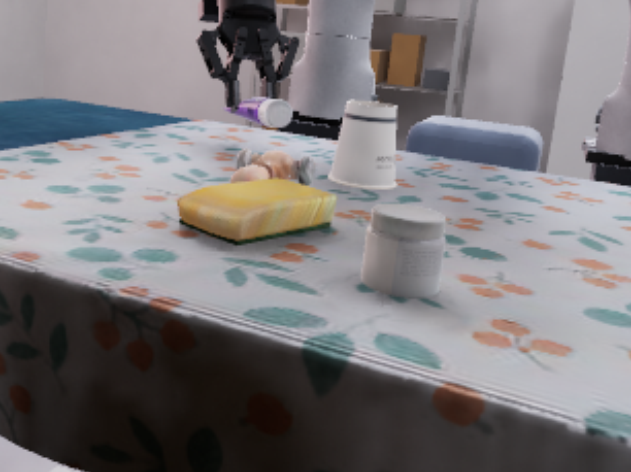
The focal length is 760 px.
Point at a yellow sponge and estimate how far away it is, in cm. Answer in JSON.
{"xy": [227, 213], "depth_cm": 55.4}
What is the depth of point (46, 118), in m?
1.099
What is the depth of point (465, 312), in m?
0.460
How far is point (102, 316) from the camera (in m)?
0.447
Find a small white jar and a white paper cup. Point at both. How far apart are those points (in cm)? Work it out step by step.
Small white jar: pixel (392, 254), depth ≈ 47.2 cm
White paper cup: pixel (372, 167), depth ≈ 79.2 cm
Gap across the image ≈ 7.3 cm
Depth gap = 79.2 - 47.2 = 32.0 cm
Distance = √(gap across the image² + depth gap²) = √(7.3² + 32.0²) = 32.8 cm
